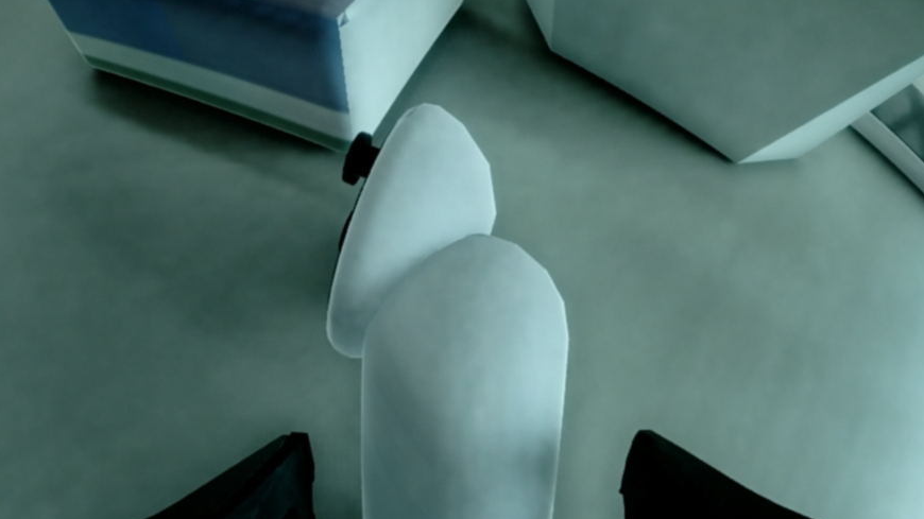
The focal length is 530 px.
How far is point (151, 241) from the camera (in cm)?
13.5
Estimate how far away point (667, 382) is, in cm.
14.2
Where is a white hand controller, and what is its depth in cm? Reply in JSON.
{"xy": [440, 342], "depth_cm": 8.3}
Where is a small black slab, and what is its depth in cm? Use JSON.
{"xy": [908, 128], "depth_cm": 17.6}
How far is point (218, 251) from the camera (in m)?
0.137
